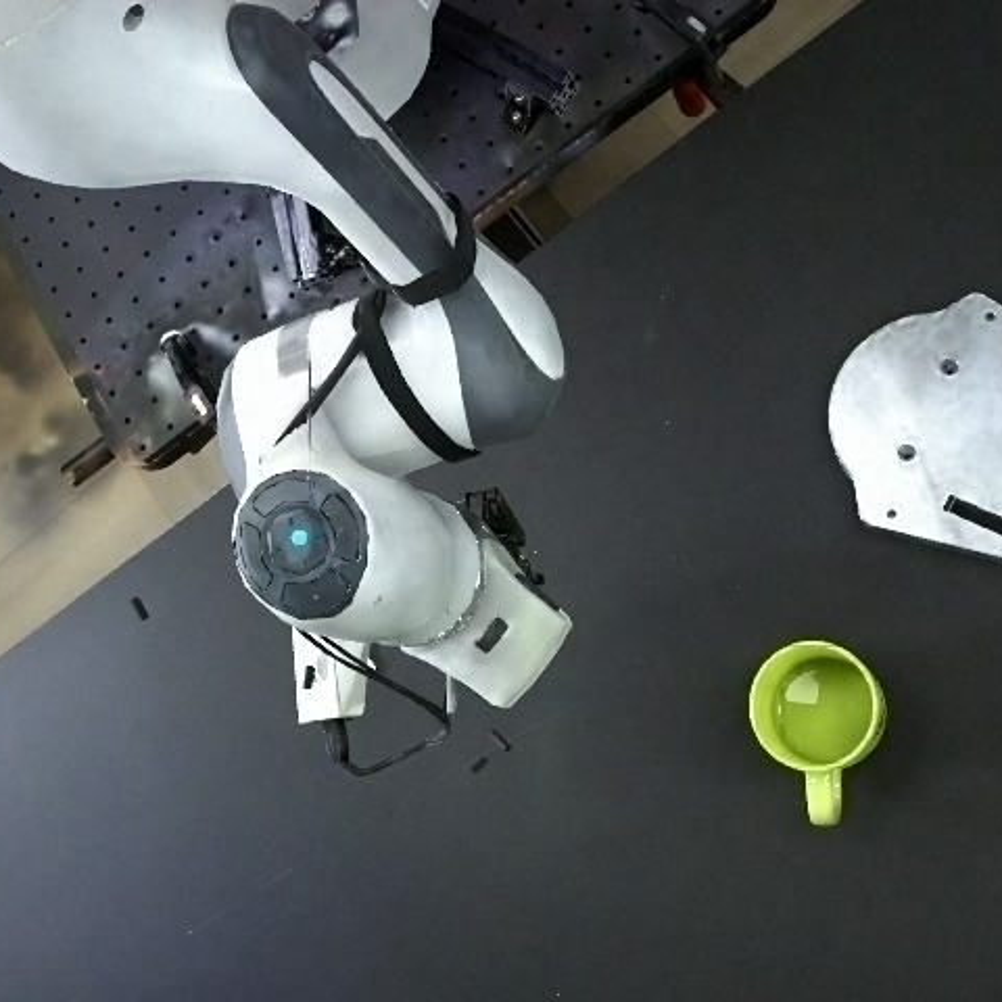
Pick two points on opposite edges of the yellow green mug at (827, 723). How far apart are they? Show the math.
Real span: about 8.4 cm
Edge pixels: (776, 757), (880, 689)
Span in pixels = sqrt((880 - 776)^2 + (757 - 689)^2) = 124 px
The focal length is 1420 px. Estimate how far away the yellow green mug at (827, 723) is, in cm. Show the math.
Distance from the camera = focal length * real span / span in pixels = 1420 * 8.4 / 124 = 96.2 cm
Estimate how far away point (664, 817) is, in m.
1.053
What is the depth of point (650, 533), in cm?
109.5
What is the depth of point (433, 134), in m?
1.193
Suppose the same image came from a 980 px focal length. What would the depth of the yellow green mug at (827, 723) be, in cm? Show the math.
Distance from the camera = focal length * real span / span in pixels = 980 * 8.4 / 124 = 66.4 cm
